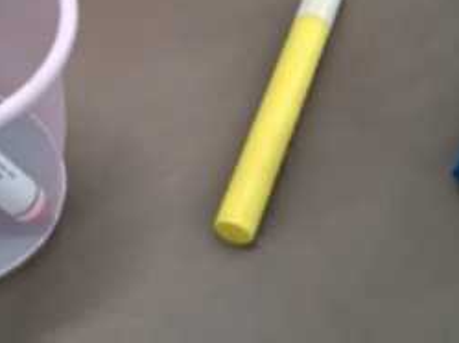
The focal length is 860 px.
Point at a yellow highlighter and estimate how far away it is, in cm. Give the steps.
Pixel: (251, 183)
Opposite edges: (254, 122), (290, 135)
Size in pixels = sqrt((290 - 254)**2 + (135 - 122)**2) = 38 px
Actual size ~ 1.4 cm
Depth = focal length * actual size / size in pixels = 860 * 1.4 / 38 = 31.7 cm
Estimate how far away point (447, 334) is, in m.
0.28
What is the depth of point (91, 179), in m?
0.31
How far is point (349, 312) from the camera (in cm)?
28.5
